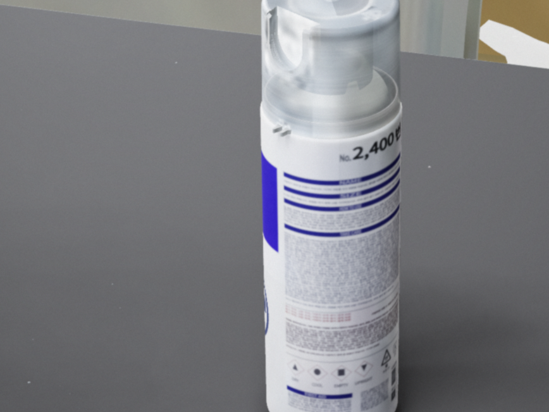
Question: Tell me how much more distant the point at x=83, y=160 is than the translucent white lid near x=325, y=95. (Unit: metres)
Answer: 0.32 m.

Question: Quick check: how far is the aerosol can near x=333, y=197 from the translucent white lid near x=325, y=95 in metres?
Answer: 0.05 m.

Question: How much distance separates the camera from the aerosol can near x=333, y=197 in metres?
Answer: 1.02 m.

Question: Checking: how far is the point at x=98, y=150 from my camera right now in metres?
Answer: 1.33 m.

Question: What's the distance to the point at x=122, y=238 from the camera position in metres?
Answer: 1.25 m.

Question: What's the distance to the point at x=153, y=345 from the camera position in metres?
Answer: 1.17 m.

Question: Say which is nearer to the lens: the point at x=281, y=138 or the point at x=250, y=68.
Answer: The point at x=281, y=138.

